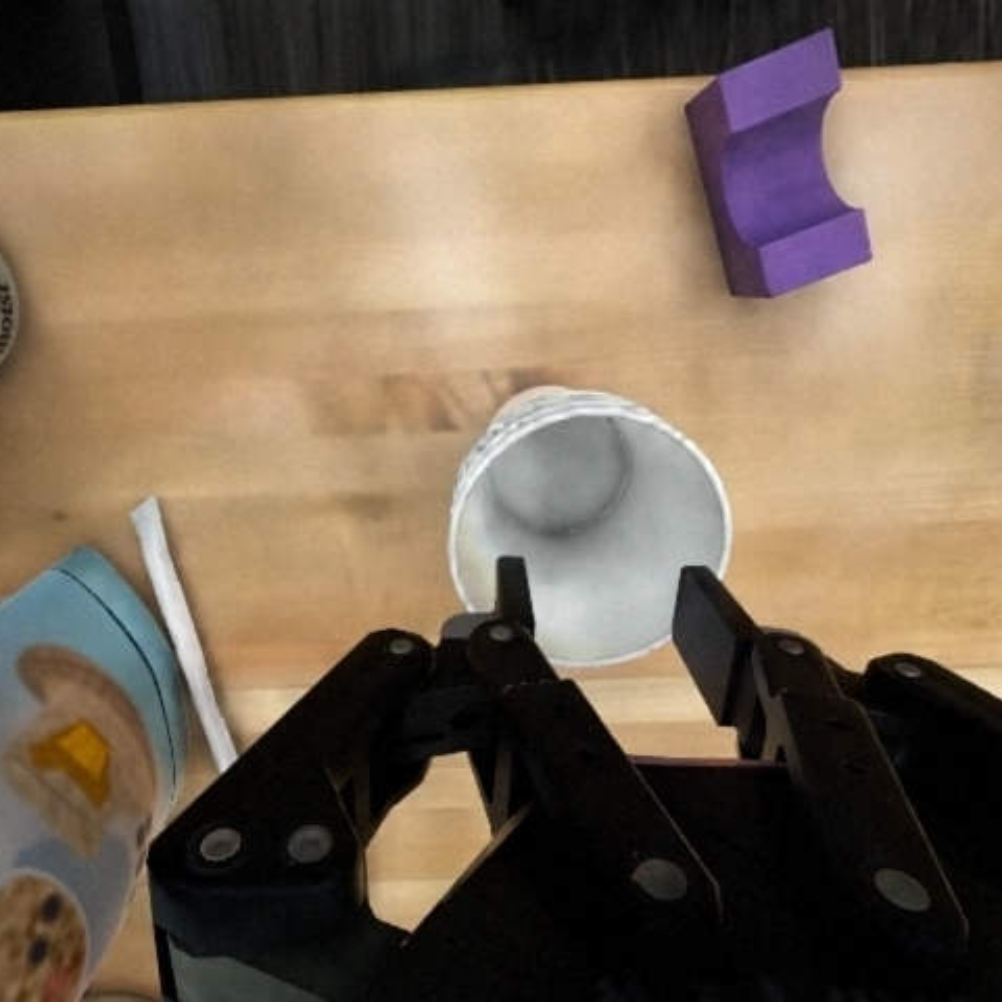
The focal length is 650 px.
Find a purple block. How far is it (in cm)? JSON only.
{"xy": [758, 168], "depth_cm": 23.8}
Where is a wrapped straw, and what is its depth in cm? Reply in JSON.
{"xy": [155, 537], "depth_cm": 30.2}
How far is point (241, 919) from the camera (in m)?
0.069
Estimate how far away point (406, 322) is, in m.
0.276
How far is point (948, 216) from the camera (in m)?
0.260
